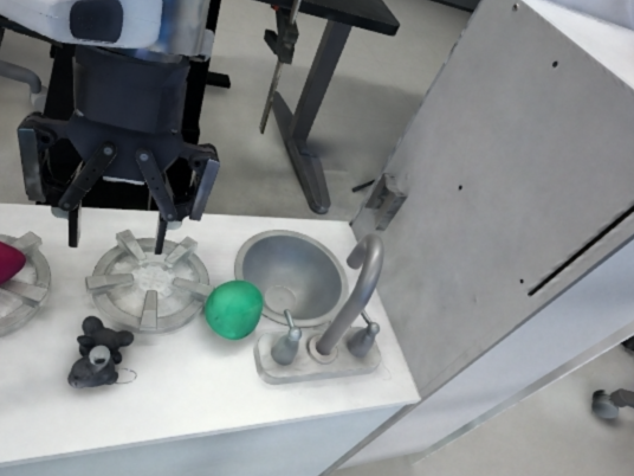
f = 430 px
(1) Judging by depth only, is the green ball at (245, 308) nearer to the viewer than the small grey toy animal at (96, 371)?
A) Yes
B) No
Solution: B) No
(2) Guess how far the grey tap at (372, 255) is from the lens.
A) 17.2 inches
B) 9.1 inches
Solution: A) 17.2 inches
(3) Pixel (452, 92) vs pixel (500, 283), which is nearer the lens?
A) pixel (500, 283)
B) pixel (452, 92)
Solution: A) pixel (500, 283)
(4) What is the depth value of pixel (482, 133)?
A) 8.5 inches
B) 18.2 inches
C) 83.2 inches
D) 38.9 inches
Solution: B) 18.2 inches
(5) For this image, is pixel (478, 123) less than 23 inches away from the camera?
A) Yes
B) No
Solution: A) Yes
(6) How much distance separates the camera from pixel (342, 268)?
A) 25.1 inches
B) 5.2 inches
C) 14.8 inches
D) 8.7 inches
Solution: A) 25.1 inches
